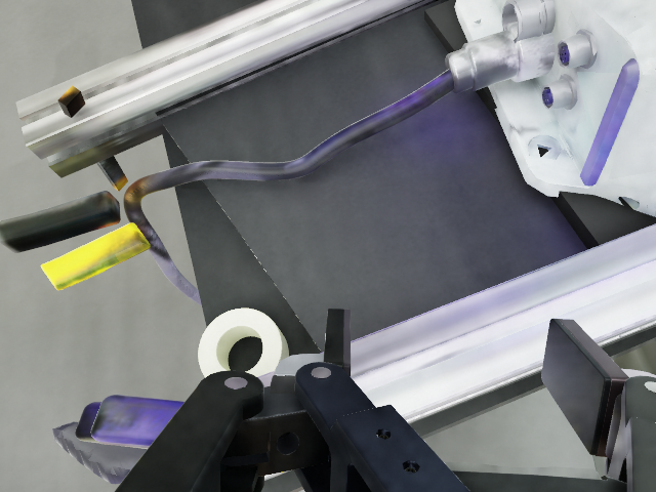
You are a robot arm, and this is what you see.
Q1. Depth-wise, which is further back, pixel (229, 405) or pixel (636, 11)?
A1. Pixel (636, 11), by depth.

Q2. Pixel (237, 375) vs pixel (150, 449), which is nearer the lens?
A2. I'd say pixel (150, 449).

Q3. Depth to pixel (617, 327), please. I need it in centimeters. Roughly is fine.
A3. It's 23 centimeters away.

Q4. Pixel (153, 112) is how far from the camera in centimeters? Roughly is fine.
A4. Maybe 35 centimeters.

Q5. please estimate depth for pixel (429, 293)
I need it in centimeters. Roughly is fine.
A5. It's roughly 27 centimeters from the lens.

